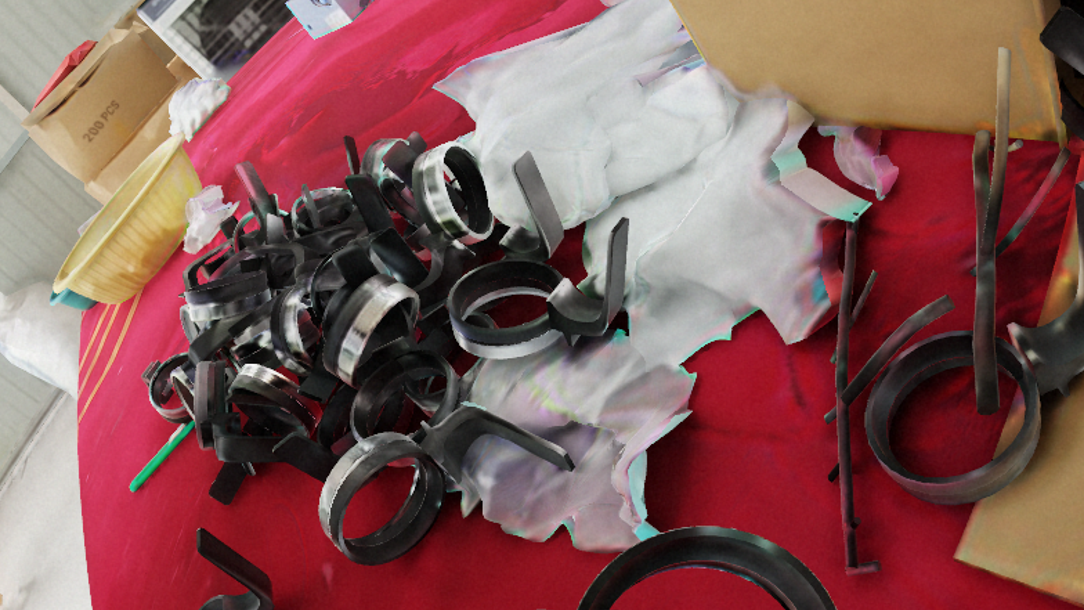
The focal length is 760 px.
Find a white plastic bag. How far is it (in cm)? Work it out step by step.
Position in the image: (707, 226)
Endpoints: (629, 331), (828, 179)
Apparent span = √((828 - 629)² + (331 - 179)²) = 250 px
Real span ≈ 13.5 cm
Distance = focal length × real span / apparent span = 760 × 13.5 / 250 = 41.0 cm
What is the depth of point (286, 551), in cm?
47.8
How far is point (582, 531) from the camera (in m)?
0.353
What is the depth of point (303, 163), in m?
0.982
